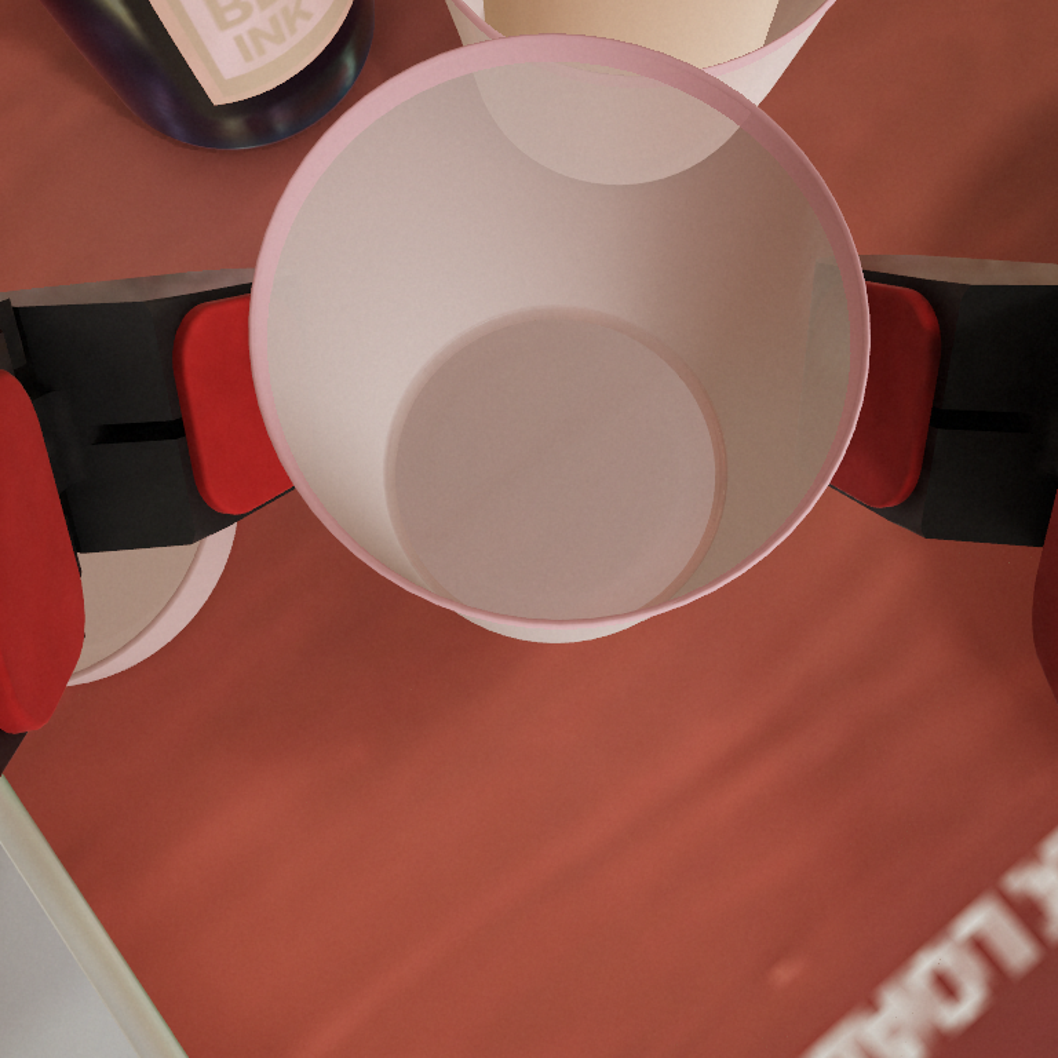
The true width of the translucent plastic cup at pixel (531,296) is 9.6 cm.
